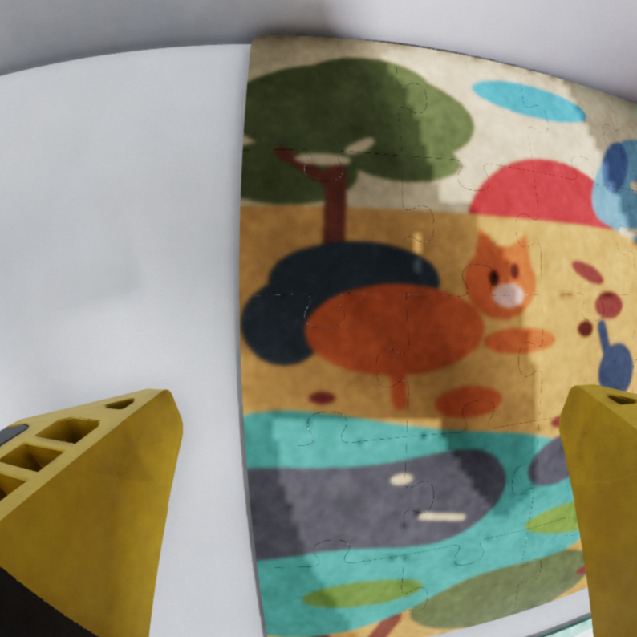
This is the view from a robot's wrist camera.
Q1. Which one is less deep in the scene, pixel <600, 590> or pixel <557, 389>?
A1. Pixel <600, 590>

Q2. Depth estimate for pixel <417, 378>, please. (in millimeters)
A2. ~132 mm

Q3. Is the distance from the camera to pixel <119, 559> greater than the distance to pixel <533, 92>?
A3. No

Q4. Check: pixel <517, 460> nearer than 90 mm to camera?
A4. No

